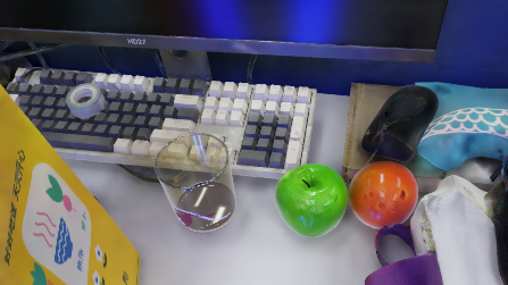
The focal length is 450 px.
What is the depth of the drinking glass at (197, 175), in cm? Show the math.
True size: about 11.3 cm
Endpoints: (179, 136), (222, 225)
Size in the image = sqrt((222 - 179)^2 + (225 - 136)^2) = 99 px
Distance from the camera = focal length * true size / size in the image = 450 * 11.3 / 99 = 51.4 cm
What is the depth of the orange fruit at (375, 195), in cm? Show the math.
True size: about 7.2 cm
Endpoints: (349, 195), (417, 195)
Size in the image = 417 - 349 = 68 px
Distance from the camera = focal length * true size / size in the image = 450 * 7.2 / 68 = 47.6 cm
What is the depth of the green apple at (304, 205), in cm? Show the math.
True size: about 8.0 cm
Endpoints: (286, 224), (337, 173)
Size in the image = sqrt((337 - 286)^2 + (224 - 173)^2) = 72 px
Distance from the camera = focal length * true size / size in the image = 450 * 8.0 / 72 = 50.0 cm
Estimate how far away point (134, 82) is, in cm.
61.2
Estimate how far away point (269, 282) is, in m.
0.483
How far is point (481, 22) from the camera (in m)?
0.541
